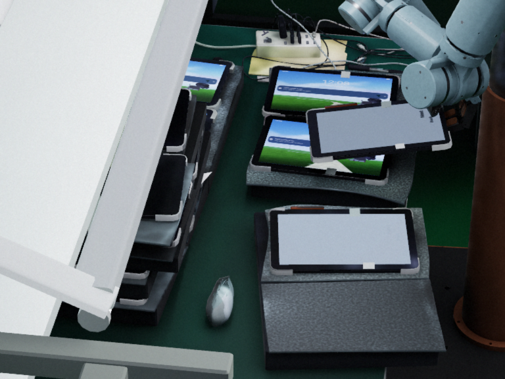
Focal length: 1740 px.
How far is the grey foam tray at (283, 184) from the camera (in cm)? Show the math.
Physical size ≈ 28.4 cm
Edge pixels: (251, 189), (412, 179)
Apparent size = √((412 - 251)² + (189 - 179)²) = 161 px
Depth = focal length × physical size / apparent size = 1740 × 28.4 / 161 = 306.9 cm
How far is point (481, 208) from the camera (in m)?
3.33
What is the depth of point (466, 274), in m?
3.48
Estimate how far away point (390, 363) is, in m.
2.72
